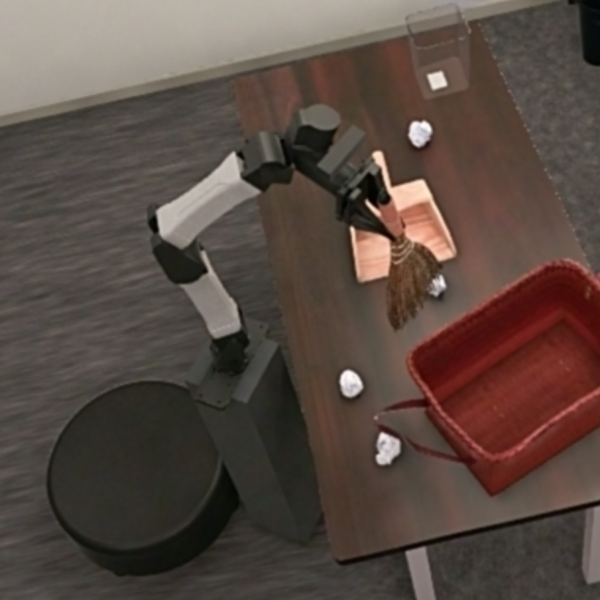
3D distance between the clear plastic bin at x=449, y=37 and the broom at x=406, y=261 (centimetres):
88
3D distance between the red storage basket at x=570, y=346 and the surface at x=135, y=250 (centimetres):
159
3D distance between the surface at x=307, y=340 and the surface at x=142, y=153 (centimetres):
152
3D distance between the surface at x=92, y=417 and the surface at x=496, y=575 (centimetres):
103
